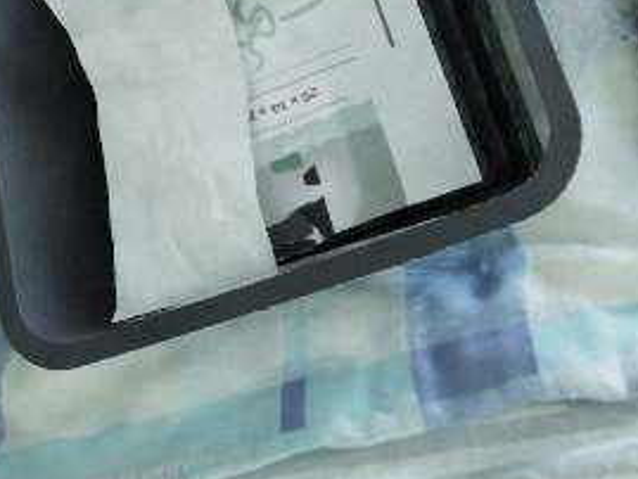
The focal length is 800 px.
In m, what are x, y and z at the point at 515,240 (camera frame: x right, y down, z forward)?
(0.093, 0.000, 0.373)

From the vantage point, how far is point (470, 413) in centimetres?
36.6

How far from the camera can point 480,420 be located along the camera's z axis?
36.5 centimetres

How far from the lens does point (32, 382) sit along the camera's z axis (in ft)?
1.497

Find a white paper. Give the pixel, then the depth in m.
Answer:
[179,93], 0.356 m

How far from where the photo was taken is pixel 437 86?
323 mm

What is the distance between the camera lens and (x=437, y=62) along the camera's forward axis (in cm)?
32.4

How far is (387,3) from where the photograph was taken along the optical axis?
332 millimetres

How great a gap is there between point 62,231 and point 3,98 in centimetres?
6.6

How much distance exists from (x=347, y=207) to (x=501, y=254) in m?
0.085

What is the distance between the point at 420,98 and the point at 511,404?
0.139 metres

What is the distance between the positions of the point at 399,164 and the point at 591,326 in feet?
0.358

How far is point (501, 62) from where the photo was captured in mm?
379

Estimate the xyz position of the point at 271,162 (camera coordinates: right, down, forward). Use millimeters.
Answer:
(-20, -34, 350)

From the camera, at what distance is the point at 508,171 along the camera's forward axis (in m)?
0.346
